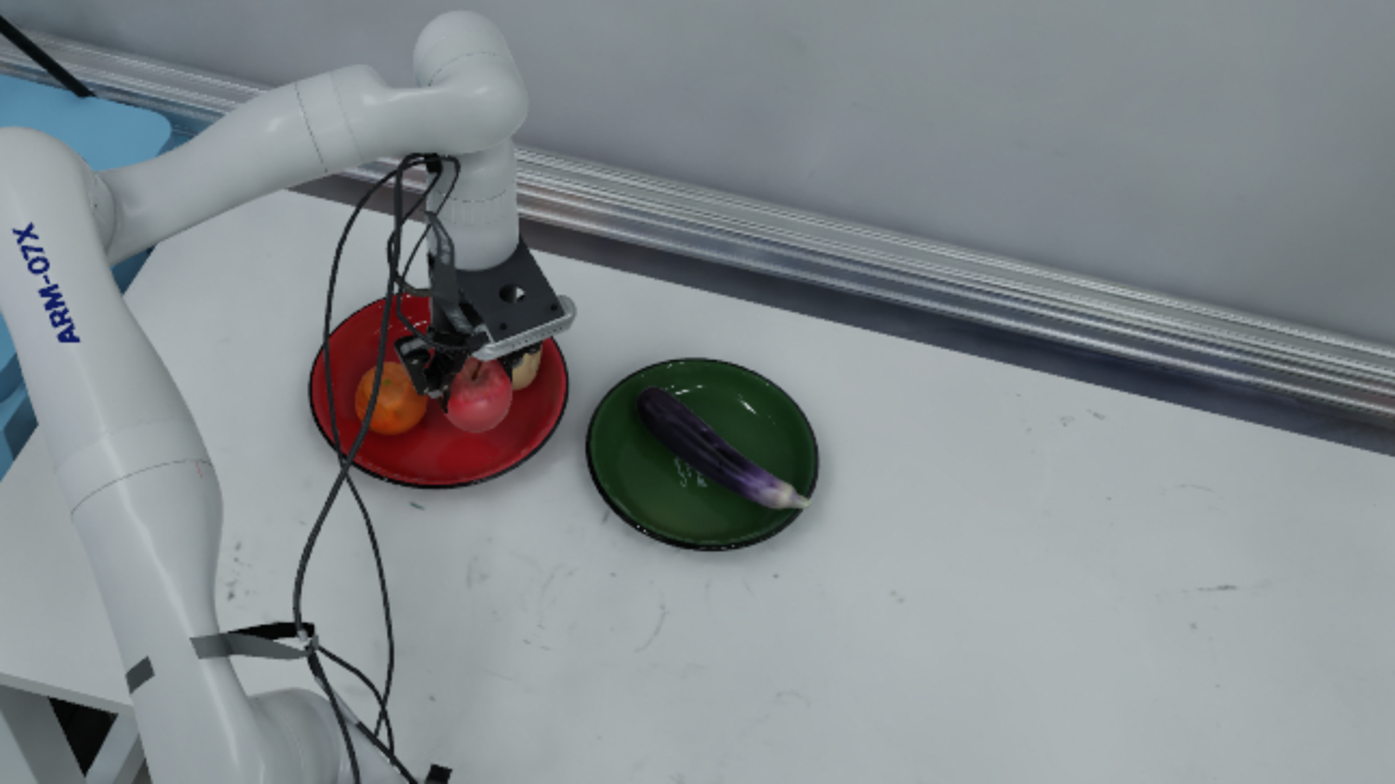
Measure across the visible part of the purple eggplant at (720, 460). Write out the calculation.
True size ≈ 17.9 cm
Endpoints: (637, 397), (782, 508)
Size in pixels = √((782 − 637)² + (508 − 397)²) = 183 px
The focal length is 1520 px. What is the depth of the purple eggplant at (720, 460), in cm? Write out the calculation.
Distance = focal length × true size / size in pixels = 1520 × 17.9 / 183 = 148.7 cm
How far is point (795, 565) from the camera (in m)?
1.421
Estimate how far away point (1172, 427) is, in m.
1.592
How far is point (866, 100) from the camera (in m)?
1.646
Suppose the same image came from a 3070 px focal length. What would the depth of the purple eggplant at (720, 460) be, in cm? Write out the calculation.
Distance = focal length × true size / size in pixels = 3070 × 17.9 / 183 = 300.3 cm
